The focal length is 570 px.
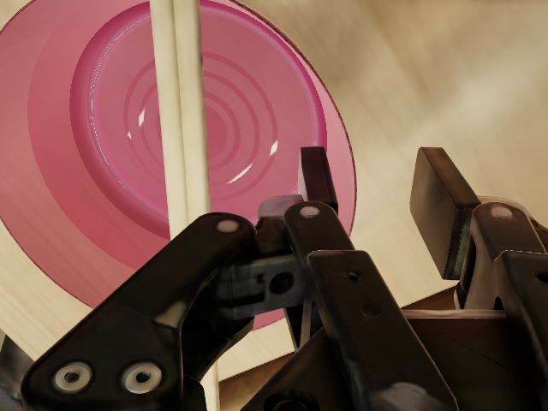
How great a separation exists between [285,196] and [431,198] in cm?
4.0

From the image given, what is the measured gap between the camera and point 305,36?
0.616 ft

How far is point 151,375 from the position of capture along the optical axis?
8.2 cm

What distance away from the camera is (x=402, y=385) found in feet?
0.252

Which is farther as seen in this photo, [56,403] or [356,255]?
[356,255]

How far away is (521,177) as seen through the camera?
0.648ft

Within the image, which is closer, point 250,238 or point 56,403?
point 56,403

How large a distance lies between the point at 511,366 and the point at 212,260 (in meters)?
0.054

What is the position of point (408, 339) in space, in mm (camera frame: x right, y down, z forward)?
(20, 20, 85)

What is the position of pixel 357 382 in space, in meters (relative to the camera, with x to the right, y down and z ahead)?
(0.011, 0.024, 0.079)

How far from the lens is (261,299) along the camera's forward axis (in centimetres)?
12.6

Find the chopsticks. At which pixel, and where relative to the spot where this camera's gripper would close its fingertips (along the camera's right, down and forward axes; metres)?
(182, 47), offset (-0.050, -0.031, -0.029)

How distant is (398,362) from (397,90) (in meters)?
0.128

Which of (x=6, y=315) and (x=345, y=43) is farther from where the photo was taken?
(x=6, y=315)

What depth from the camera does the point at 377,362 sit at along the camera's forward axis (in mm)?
80

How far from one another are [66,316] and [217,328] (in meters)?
0.178

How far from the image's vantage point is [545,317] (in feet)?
0.293

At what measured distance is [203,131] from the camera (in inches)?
6.09
